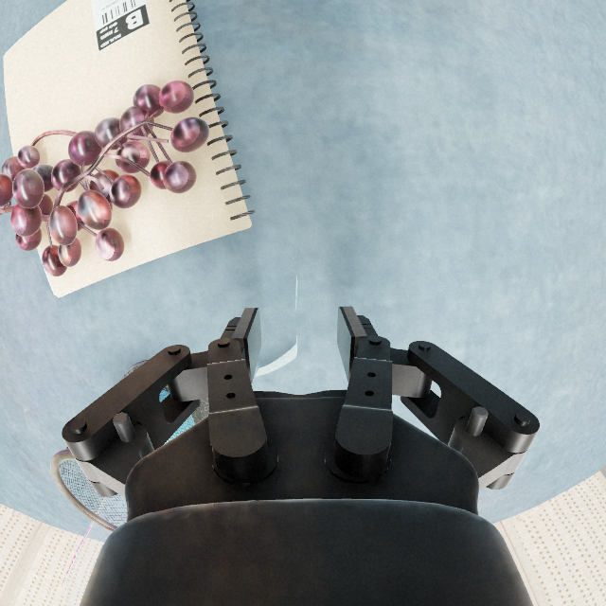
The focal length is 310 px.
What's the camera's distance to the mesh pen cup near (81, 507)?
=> about 12.6 cm
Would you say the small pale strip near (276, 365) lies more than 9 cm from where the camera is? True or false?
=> true
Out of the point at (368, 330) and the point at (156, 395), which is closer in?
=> the point at (156, 395)
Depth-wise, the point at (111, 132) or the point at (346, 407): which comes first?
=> the point at (346, 407)
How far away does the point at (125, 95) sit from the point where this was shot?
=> about 12.8 cm
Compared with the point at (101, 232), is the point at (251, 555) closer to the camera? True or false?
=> true
